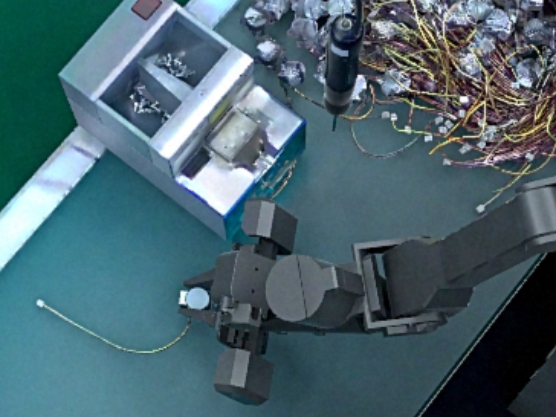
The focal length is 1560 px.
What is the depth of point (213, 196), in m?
1.466
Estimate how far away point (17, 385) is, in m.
1.522
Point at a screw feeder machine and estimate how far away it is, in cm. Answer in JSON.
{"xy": [208, 93], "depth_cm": 143.4}
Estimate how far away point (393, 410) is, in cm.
148.7
